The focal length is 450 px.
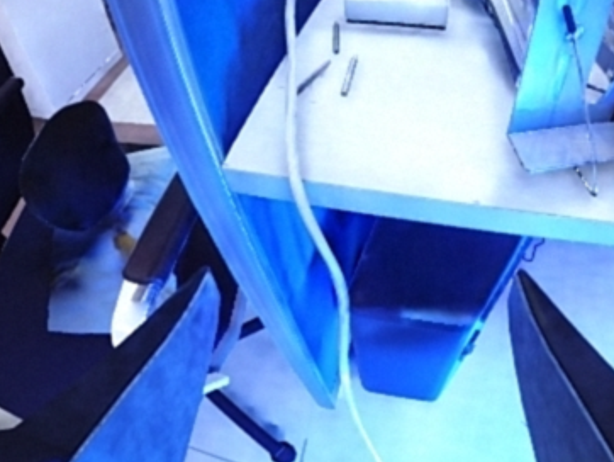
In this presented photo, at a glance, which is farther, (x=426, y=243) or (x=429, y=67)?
(x=426, y=243)

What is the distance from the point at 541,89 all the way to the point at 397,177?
0.100 meters

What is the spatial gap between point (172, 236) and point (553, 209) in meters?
0.305

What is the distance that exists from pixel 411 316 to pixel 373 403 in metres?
0.460

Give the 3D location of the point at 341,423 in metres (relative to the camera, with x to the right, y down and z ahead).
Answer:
(0.059, 0.405, 0.884)

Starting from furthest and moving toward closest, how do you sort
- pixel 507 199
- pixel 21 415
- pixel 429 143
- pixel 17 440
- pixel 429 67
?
pixel 21 415
pixel 429 67
pixel 429 143
pixel 507 199
pixel 17 440

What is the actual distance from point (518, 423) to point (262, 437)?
0.519 meters

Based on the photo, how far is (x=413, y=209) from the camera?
0.264 metres

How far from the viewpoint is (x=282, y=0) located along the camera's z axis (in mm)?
322

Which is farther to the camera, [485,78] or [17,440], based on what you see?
[485,78]

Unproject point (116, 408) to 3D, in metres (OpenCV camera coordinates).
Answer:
(-0.036, 0.033, 0.074)

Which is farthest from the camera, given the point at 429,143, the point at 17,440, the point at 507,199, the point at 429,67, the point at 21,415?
the point at 21,415

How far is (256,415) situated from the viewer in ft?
3.016

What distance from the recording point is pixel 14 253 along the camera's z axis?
2.174 ft

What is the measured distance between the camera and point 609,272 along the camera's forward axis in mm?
950

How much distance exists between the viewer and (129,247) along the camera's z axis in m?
0.598

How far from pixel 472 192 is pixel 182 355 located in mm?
205

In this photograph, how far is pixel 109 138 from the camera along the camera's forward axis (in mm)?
573

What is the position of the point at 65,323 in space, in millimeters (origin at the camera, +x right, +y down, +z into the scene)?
(-340, 136, 562)

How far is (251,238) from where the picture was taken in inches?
14.11

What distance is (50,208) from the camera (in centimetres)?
52.0

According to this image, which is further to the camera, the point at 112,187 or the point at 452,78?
the point at 112,187

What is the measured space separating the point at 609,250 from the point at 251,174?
42.64 inches
